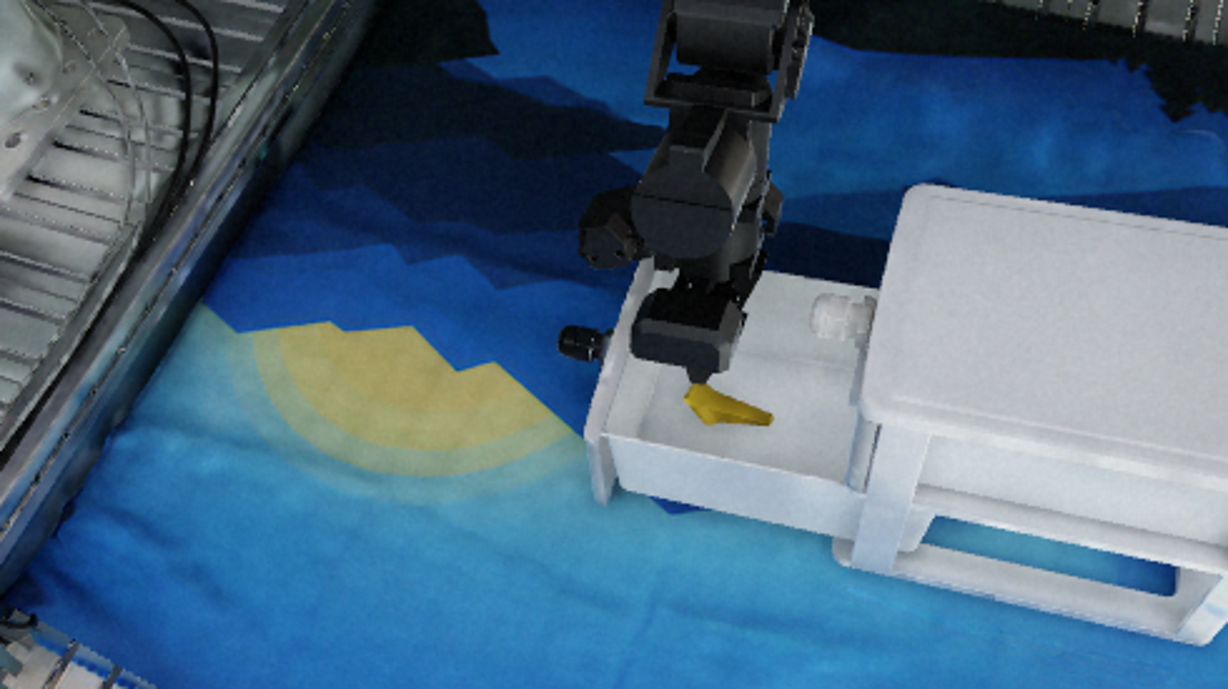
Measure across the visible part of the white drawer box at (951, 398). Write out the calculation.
Actual span ≈ 25.9 cm
Edge pixels: (924, 583), (981, 193)
Span in pixels = √((981 - 924)² + (583 - 193)²) = 394 px
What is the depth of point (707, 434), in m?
0.919
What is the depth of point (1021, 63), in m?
1.085
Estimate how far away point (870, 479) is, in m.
0.758
